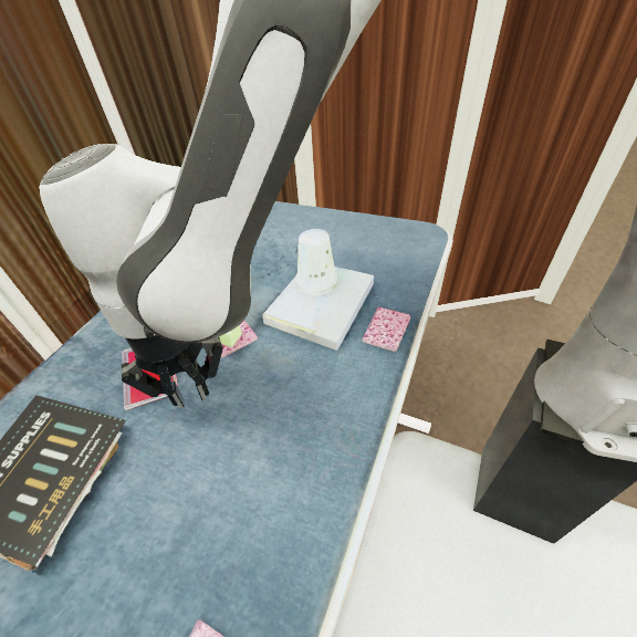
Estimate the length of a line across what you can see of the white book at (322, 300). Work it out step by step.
Actual size ≈ 15.1 cm
Edge pixels: (285, 287), (357, 313)
Size in the image = √((357 - 285)² + (313 - 287)²) = 77 px
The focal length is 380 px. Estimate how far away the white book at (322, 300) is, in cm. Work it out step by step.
Depth = focal length × actual size / size in the image = 380 × 15.1 / 77 = 74.5 cm
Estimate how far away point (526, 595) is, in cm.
66.1
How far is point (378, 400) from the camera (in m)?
0.56
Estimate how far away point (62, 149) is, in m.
0.94
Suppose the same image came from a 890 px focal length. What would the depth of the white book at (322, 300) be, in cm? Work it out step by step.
Depth = focal length × actual size / size in the image = 890 × 15.1 / 77 = 174.5 cm
